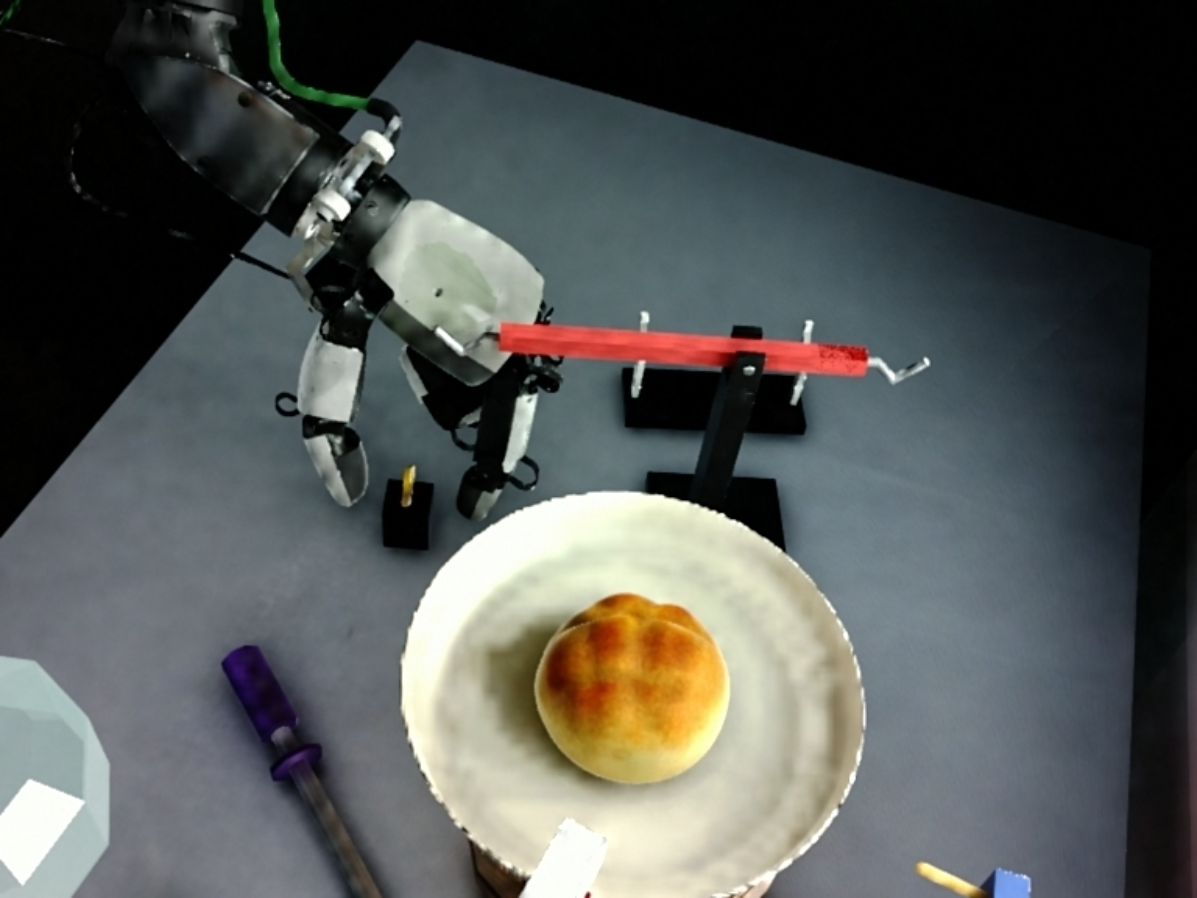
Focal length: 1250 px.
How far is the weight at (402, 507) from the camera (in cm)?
66.3
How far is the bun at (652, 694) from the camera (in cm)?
51.4
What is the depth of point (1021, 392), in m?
0.827
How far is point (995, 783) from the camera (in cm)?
63.7
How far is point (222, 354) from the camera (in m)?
0.770
